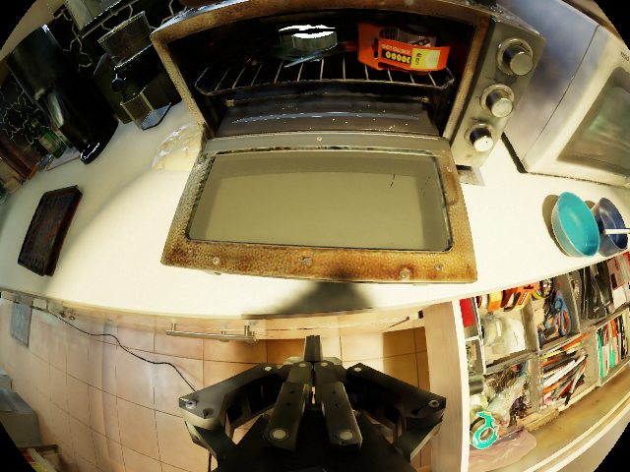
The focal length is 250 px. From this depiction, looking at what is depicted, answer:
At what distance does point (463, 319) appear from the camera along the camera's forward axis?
395 millimetres

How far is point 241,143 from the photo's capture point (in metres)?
0.317

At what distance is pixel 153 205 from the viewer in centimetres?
38.9

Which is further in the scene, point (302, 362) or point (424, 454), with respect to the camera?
point (424, 454)

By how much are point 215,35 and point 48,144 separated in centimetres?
86.8

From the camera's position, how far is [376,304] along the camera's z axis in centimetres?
28.1

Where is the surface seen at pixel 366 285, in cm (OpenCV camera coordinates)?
(6.1, 5.9, 29.2)

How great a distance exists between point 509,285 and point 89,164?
0.990 m

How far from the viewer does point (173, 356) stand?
113.8 centimetres

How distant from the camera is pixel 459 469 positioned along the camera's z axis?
0.716ft

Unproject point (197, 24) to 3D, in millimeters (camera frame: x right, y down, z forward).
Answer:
(-118, -212, 169)

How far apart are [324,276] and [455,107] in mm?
247

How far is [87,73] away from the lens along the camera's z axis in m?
0.435

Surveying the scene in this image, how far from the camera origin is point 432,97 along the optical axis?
0.306 m

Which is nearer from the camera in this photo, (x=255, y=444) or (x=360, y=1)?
(x=255, y=444)

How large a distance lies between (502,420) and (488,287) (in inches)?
12.37

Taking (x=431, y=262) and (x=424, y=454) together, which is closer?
(x=431, y=262)
